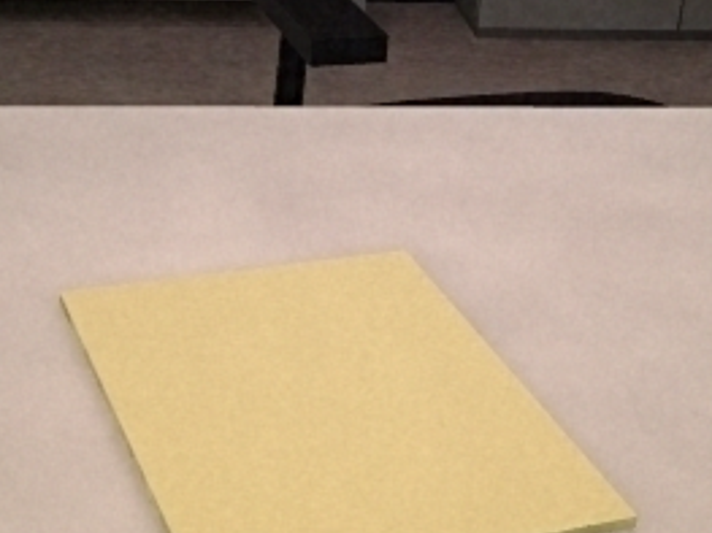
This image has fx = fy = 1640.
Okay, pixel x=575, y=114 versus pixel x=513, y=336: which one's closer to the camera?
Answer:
Should be pixel x=513, y=336.
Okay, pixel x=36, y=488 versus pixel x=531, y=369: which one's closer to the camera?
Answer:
Should be pixel x=36, y=488.
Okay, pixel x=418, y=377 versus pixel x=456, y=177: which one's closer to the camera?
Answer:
Should be pixel x=418, y=377.
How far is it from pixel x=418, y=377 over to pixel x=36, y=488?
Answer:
Around 209 millimetres.
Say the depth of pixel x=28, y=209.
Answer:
Its depth is about 1024 millimetres.
